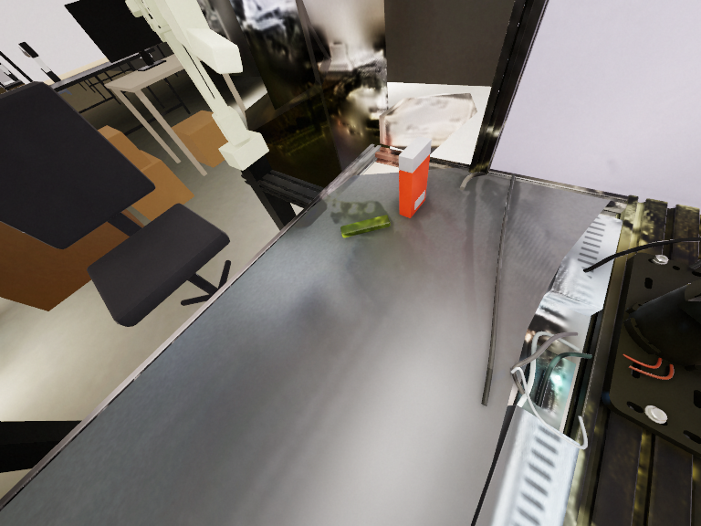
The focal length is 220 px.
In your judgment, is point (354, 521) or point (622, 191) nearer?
point (354, 521)

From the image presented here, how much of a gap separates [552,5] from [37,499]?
2.678 feet

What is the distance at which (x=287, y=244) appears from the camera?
0.406 metres

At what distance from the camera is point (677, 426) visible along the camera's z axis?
0.189 metres

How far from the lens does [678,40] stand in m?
0.229

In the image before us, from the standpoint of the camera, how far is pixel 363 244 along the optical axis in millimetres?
372

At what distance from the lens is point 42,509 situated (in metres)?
0.247

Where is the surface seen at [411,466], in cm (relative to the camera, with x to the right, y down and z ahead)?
(5.7, 19.2, 21.1)

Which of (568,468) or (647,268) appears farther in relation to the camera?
(647,268)

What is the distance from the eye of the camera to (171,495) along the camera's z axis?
0.763ft

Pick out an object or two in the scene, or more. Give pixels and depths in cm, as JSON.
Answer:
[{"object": "wire", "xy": [497, 283], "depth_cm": 28.7}, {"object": "orange packet", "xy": [418, 170], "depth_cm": 32.4}, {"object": "small green block", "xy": [356, 228], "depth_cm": 37.9}]

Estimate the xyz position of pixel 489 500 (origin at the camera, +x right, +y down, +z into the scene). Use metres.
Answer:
(0.119, 0.202, 0.190)

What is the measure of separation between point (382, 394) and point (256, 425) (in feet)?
0.483

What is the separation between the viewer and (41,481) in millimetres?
263

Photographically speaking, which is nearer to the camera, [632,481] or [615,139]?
[632,481]

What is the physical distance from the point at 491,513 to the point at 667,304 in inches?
9.51

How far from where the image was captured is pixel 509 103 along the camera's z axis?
31.6cm

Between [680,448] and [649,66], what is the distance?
15.19 inches
